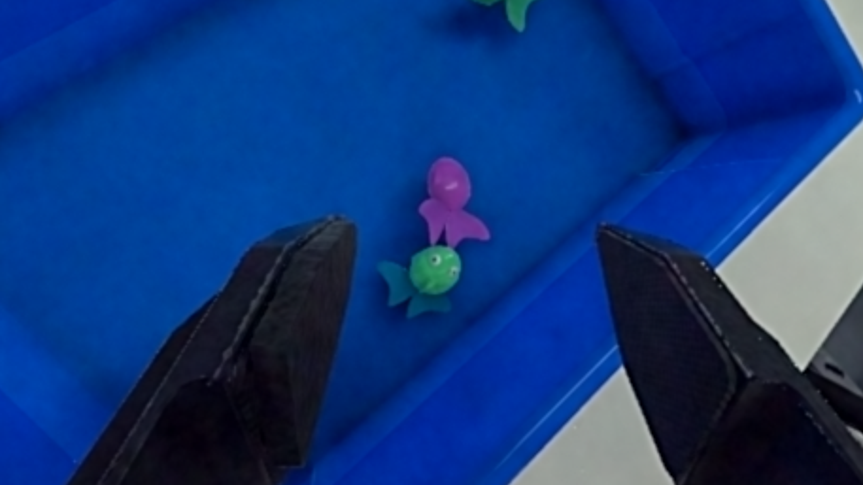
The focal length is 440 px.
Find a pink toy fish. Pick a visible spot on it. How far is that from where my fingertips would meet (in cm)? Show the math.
Where the fingertips would meet: at (482, 228), depth ~ 10.5 cm
Pink toy fish: at (456, 183), depth ~ 16.0 cm
Ahead = object depth - fingertip depth = 16.0 - 10.5 = 5.5 cm
Right of the fingertips ~ -0.9 cm
Down from the fingertips ~ -1.4 cm
Straight-line distance = sqrt(ahead**2 + right**2 + down**2) = sqrt(5.5**2 + (-0.9)**2 + (-1.4)**2) = 5.7 cm
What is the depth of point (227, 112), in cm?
17.2
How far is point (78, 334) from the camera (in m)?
0.157
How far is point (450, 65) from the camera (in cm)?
19.8
